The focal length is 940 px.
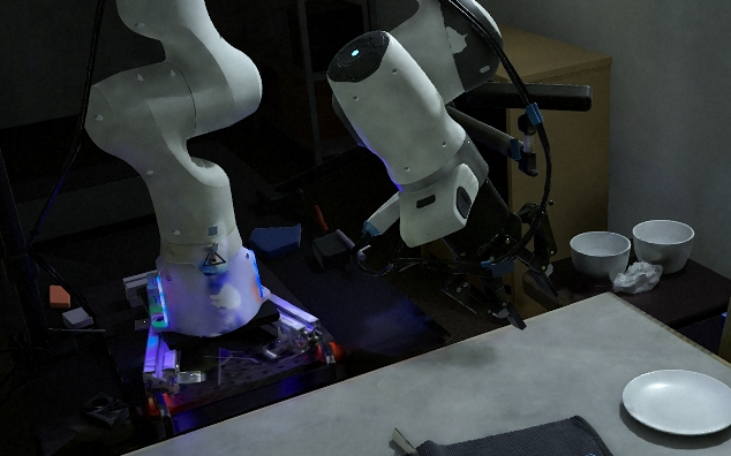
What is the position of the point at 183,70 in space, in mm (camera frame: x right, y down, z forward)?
(-241, -209, 1246)

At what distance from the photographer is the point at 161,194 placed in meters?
1.29

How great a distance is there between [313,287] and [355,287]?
0.244 ft

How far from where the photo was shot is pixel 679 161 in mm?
2488

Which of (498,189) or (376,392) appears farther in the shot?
(498,189)

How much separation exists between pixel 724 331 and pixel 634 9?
1.40 meters

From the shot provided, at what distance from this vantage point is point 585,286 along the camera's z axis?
2112 millimetres

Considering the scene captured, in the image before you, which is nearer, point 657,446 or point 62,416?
point 657,446

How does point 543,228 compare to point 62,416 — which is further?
point 62,416

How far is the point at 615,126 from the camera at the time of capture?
270.7 centimetres

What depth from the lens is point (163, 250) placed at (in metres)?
1.35

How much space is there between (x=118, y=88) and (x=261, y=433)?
1.573ft

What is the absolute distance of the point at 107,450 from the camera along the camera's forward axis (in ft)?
4.02

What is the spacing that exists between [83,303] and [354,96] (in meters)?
0.78

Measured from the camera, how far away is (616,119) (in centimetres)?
269.4

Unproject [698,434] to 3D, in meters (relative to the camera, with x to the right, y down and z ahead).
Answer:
(0.390, 0.243, 1.095)

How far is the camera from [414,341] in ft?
4.63
